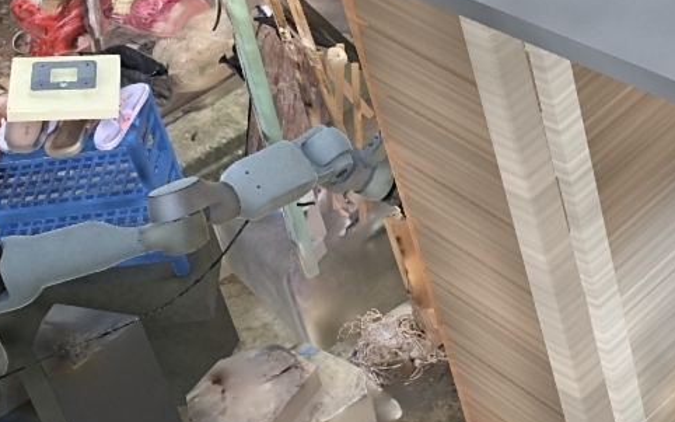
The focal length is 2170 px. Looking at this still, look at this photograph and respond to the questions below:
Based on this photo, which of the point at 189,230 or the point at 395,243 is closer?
the point at 189,230

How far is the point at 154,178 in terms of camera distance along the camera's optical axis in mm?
4080

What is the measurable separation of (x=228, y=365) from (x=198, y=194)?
0.71 meters

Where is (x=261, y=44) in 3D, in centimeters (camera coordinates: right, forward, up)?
(-15.7, 447.7, 34.3)

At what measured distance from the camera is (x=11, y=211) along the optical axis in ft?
13.63

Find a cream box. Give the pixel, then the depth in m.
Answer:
(62, 93), 3.986 m

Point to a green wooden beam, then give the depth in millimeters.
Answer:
(240, 18), 4022 millimeters

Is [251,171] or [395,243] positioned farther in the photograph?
[395,243]

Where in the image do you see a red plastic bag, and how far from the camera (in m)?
[42,16], 4.659 m

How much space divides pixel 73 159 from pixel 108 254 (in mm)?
575

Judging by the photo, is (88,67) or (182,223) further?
(88,67)

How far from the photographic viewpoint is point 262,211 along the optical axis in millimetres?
3811

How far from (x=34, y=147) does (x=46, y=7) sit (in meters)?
0.73

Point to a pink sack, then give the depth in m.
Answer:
[170, 2], 4.547 m

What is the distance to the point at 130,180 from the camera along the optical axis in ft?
13.59

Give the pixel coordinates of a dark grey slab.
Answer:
(136, 407)

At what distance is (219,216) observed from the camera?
375.6cm

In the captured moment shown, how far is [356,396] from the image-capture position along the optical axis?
4.25m

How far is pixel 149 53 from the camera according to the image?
471.9 centimetres

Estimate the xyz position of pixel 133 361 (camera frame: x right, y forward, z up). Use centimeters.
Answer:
(-39.1, 420.9, -28.8)

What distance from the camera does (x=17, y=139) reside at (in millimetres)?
4015

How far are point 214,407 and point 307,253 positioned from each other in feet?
1.16
